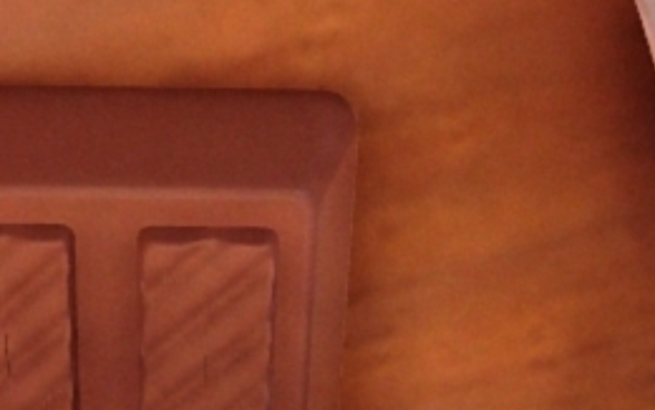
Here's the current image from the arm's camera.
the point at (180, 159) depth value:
0.121 meters
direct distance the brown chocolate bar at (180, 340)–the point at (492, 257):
0.026 meters
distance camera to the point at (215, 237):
0.119 meters
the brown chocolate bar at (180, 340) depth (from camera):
0.123 meters
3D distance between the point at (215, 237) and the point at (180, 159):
0.006 meters
